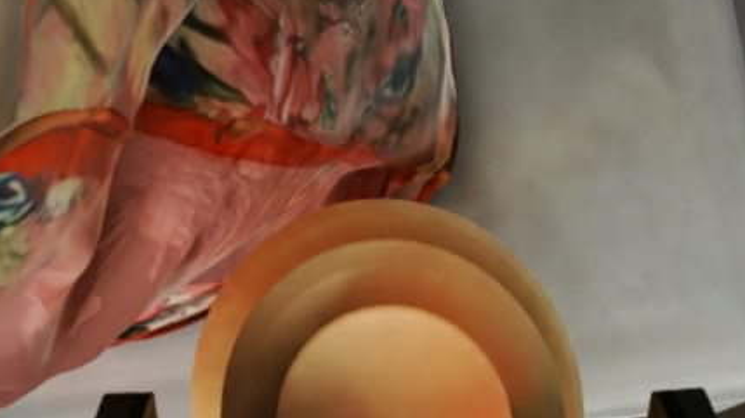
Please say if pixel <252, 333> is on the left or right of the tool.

left

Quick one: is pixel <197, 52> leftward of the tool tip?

yes

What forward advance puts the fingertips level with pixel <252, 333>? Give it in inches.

0.7

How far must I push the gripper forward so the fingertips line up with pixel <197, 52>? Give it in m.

0.133

